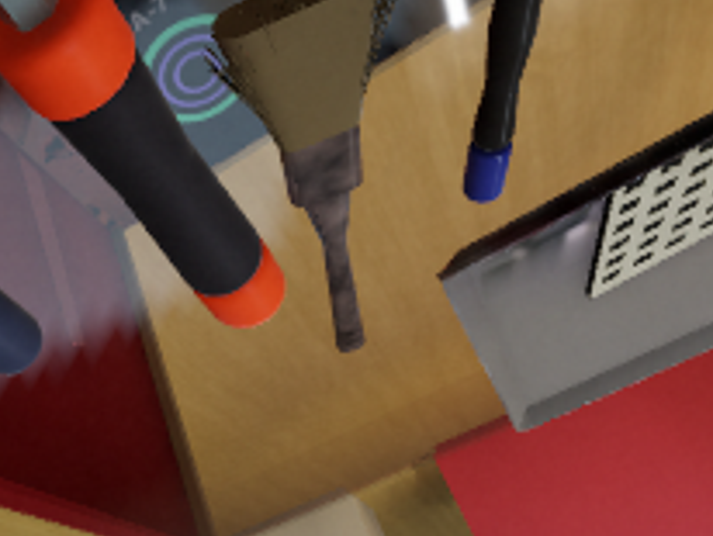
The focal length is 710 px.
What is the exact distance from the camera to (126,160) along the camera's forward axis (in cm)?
16.8

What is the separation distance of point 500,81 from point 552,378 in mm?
279

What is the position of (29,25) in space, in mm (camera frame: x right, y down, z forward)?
(-67, -49, 139)

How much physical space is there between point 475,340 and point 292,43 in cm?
21.0

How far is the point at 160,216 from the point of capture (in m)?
0.188

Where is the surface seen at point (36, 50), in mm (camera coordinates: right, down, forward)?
(-65, -44, 138)

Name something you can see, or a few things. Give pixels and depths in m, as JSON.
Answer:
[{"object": "flat brush", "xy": [320, 46], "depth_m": 0.189}, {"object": "long screwdriver", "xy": [507, 57], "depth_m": 0.223}]

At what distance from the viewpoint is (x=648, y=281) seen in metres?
0.408

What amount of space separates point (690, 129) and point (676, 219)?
0.214 ft

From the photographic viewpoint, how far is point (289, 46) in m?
0.185

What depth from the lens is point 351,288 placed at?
288 mm

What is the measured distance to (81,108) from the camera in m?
0.150

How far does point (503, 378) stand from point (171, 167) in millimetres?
290

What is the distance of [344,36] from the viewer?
190mm

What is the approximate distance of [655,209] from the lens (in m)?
0.342
